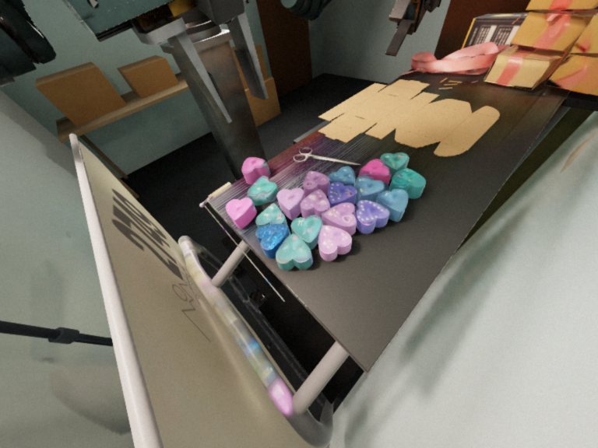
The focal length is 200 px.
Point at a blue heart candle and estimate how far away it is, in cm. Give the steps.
Pixel: (366, 187)
Edge pixels: (355, 190), (388, 188)
Span in pixels = sqrt((388 - 355)**2 + (190 - 188)**2) = 33 px
True span ~ 4.3 cm
Distance from the camera = focal length * true span / span in pixels = 200 * 4.3 / 33 = 26.1 cm
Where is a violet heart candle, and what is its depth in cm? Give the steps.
Pixel: (378, 213)
Edge pixels: (355, 213), (386, 222)
Span in pixels = sqrt((386 - 355)**2 + (222 - 213)**2) = 32 px
True span ~ 4.2 cm
Distance from the camera = focal length * true span / span in pixels = 200 * 4.2 / 32 = 26.2 cm
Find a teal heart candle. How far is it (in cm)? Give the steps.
Pixel: (267, 194)
Edge pixels: (255, 181), (270, 202)
Span in pixels = sqrt((270 - 255)**2 + (202 - 181)**2) = 26 px
True span ~ 4.1 cm
Distance from the camera = focal length * true span / span in pixels = 200 * 4.1 / 26 = 31.5 cm
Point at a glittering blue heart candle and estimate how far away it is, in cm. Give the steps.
Pixel: (266, 240)
Edge pixels: (260, 245), (290, 231)
Span in pixels = sqrt((290 - 260)**2 + (245 - 231)**2) = 33 px
True span ~ 4.2 cm
Distance from the camera = focal length * true span / span in pixels = 200 * 4.2 / 33 = 25.5 cm
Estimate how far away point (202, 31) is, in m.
0.454
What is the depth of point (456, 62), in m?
0.463
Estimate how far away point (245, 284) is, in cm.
142.9
